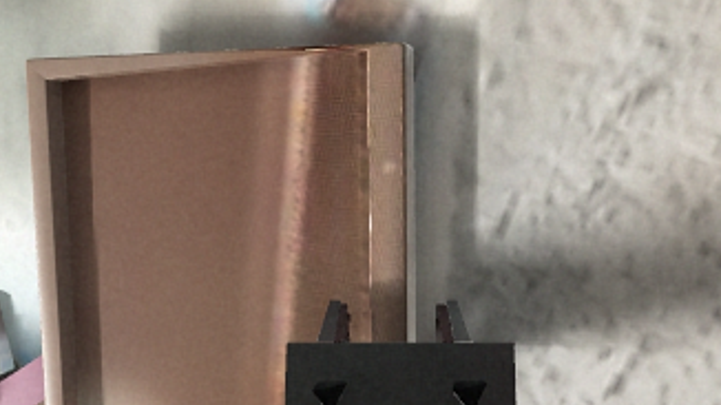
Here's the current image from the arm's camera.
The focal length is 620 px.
How far is the spot at pixel x=186, y=357 beyond the spot at pixel x=385, y=352 as seen from the camera (cm)?
15 cm
I need to know: is the spot at pixel x=12, y=395 nearer the camera than the spot at pixel x=255, y=149 is?
Nope
Checking: how far is the spot at pixel x=352, y=335 from my camera right now (cm)?
20 cm
Determine the distance from the spot at pixel x=255, y=149 to the spot at pixel x=385, y=352. (Unit: cm)
14 cm
the depth at the spot at pixel x=93, y=74 (cm)?
21 cm
